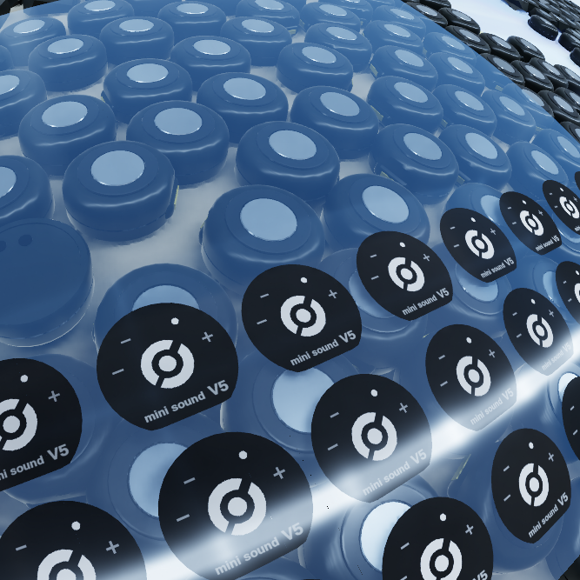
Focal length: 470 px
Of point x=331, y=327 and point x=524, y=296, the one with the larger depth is point x=524, y=296.
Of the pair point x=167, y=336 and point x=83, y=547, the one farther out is point x=167, y=336.
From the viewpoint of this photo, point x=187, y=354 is 8 centimetres away.
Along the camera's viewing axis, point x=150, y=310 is 8 centimetres out.
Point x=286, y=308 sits 9 centimetres from the camera.
